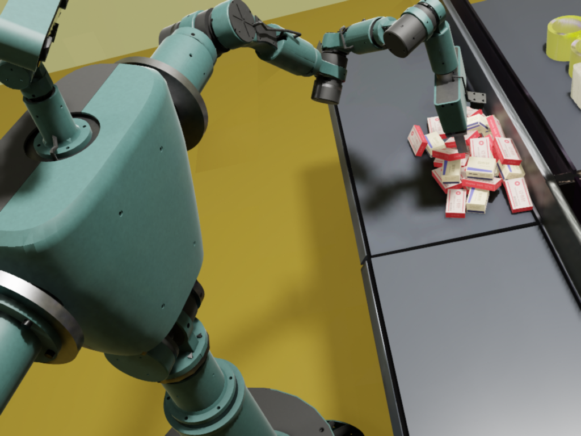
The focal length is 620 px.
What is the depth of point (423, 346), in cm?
106.9
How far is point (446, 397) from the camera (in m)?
0.995
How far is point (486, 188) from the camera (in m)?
1.245
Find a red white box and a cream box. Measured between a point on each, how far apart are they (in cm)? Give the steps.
Red white box: pixel (485, 183), depth ≈ 124.2 cm
Cream box: pixel (480, 164), depth ≈ 124.9 cm
Gap in the image plane ≈ 3.9 cm
Depth gap = 124.9 - 124.2 = 0.7 cm
Total distance = √(gap in the image plane² + depth gap²) = √(3.9² + 0.7²) = 4.0 cm
